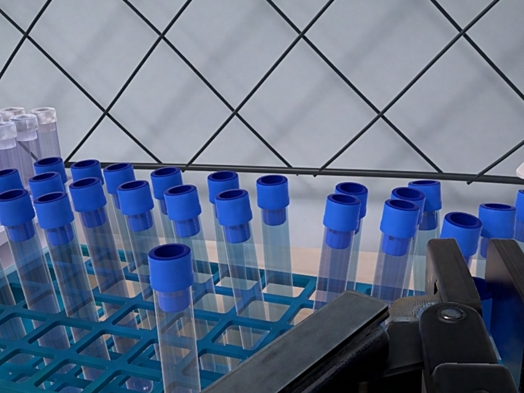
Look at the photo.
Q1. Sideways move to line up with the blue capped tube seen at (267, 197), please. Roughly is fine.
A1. 6 cm to the left

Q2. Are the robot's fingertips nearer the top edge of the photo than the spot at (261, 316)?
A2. yes

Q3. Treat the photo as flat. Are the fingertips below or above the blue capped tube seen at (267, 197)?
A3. below

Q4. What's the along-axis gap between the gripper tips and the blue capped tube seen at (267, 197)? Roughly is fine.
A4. 10 cm

